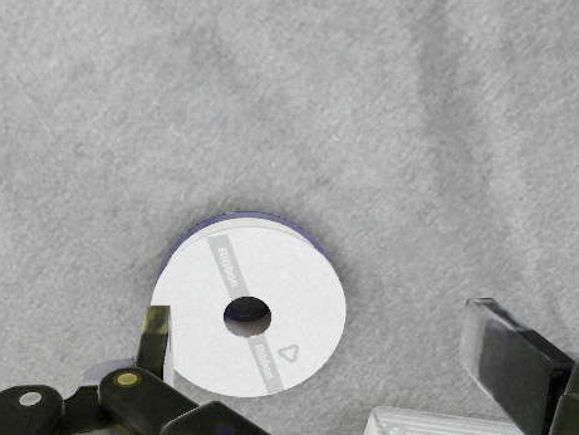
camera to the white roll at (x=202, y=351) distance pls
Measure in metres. 0.227 metres
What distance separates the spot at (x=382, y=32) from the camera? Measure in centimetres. 20.9 centimetres
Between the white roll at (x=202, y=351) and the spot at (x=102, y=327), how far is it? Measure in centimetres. 5.2 centimetres
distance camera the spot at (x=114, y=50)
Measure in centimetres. 19.7 centimetres
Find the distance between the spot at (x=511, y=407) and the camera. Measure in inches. 5.6 inches
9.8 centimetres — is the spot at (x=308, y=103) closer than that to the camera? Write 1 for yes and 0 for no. 0
